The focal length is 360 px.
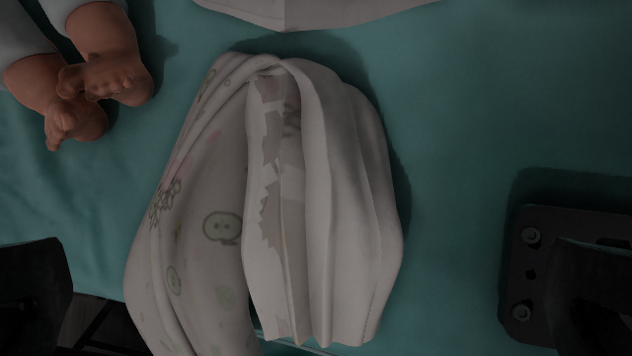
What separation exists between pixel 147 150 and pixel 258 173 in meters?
0.111

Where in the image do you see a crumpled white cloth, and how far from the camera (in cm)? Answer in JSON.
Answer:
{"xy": [297, 199], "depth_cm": 17.3}

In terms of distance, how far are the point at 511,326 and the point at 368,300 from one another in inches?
2.83

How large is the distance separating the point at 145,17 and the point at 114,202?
0.424 ft

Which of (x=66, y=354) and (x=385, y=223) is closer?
(x=385, y=223)

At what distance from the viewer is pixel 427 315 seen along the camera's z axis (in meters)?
0.210

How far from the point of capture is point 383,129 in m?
0.217

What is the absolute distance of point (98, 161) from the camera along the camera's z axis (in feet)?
0.812

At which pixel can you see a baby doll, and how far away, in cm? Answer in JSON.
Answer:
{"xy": [51, 96], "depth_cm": 22.2}

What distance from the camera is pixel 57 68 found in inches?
9.01

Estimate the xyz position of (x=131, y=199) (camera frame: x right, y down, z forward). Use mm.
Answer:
(-126, 15, 245)

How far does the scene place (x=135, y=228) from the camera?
0.243 metres

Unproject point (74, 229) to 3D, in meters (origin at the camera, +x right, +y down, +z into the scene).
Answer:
(-0.170, 0.036, 0.251)

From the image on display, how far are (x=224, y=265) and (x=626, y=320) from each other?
0.204m

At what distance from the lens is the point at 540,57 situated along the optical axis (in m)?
0.201

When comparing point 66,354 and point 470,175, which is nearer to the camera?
point 470,175

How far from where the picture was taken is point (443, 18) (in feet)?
0.690

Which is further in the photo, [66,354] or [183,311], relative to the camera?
[66,354]

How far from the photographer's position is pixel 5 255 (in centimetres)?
5.8
